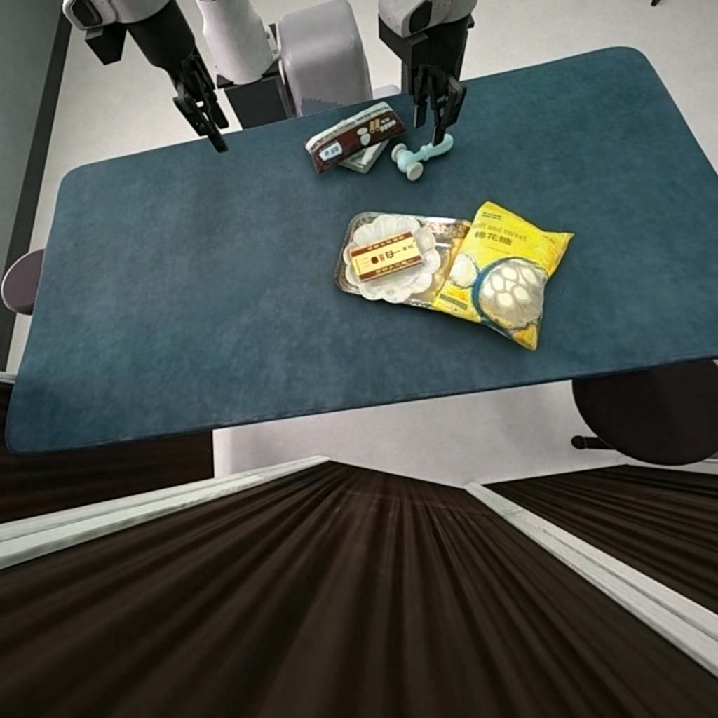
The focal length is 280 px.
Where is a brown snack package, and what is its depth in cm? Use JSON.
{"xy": [364, 125], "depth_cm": 59.1}
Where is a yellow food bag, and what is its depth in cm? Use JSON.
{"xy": [503, 290], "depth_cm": 43.4}
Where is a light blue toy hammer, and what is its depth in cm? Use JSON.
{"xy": [411, 167], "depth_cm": 55.5}
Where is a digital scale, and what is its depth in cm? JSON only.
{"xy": [368, 154], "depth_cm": 59.7}
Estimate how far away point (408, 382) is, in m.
0.473
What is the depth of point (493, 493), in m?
0.840
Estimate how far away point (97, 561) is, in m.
0.213
